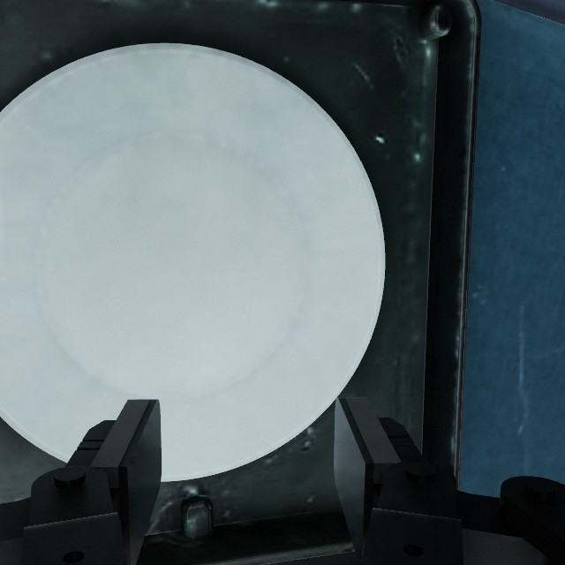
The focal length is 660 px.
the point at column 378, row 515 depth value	3.5 inches
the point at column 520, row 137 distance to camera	14.3 inches
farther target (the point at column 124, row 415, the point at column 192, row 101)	the point at column 192, row 101
